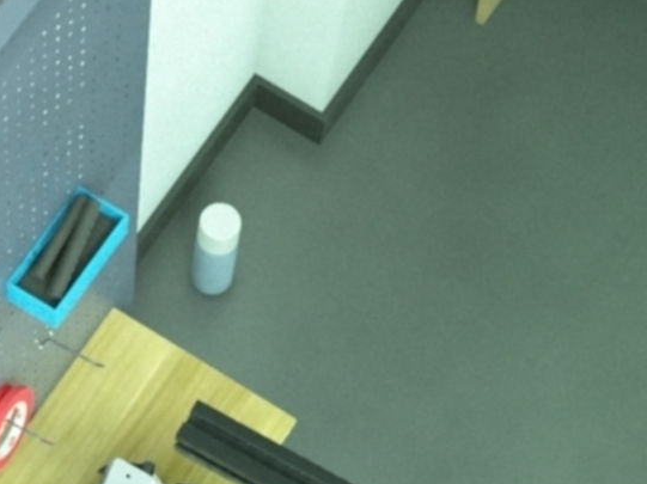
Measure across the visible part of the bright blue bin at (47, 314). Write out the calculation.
True size ≈ 15.9 cm
Opposite edges: (27, 311), (107, 203)
Apparent size = √((107 − 27)² + (311 − 203)²) = 134 px
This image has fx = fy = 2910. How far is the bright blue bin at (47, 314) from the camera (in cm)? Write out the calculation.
Distance from the camera = focal length × true size / apparent size = 2910 × 15.9 / 134 = 345.3 cm
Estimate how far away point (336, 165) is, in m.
4.709
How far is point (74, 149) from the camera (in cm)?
329.3
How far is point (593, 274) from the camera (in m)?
4.664
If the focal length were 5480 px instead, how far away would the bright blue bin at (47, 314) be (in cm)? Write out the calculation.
Distance from the camera = focal length × true size / apparent size = 5480 × 15.9 / 134 = 650.2 cm
